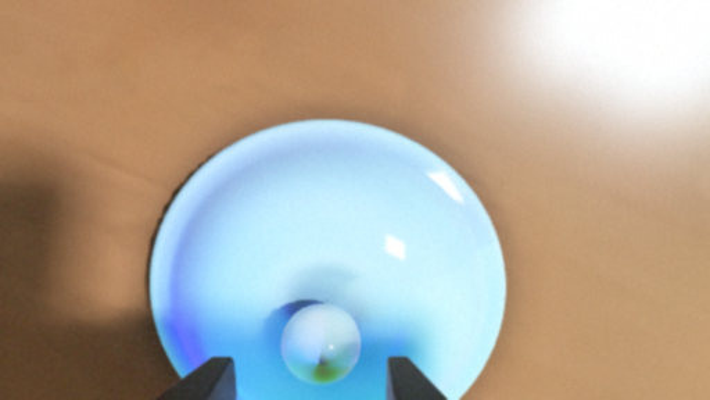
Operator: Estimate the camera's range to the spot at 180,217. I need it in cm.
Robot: ~13.3cm
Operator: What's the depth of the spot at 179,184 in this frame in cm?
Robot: ~14.1cm
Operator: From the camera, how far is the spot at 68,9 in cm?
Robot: ~13.1cm
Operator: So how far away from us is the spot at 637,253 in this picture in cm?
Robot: ~14.6cm
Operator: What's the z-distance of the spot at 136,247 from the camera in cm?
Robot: ~14.4cm
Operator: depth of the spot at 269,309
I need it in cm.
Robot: ~12.2cm
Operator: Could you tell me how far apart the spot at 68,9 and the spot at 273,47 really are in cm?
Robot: ~5.6cm
